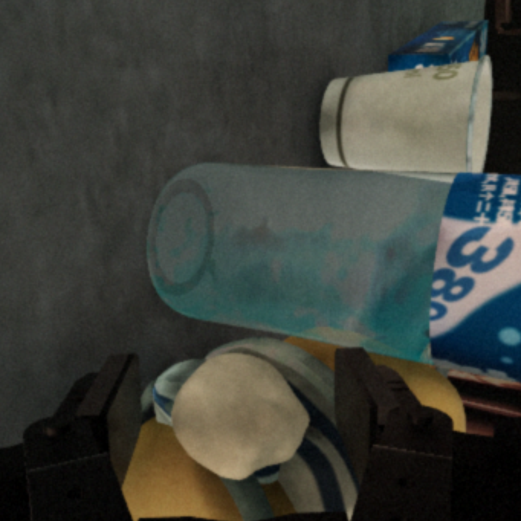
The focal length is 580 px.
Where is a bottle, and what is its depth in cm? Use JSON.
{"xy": [472, 294], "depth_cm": 15.2}
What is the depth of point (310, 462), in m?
0.155
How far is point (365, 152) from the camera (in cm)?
33.1
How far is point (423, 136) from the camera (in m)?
0.307
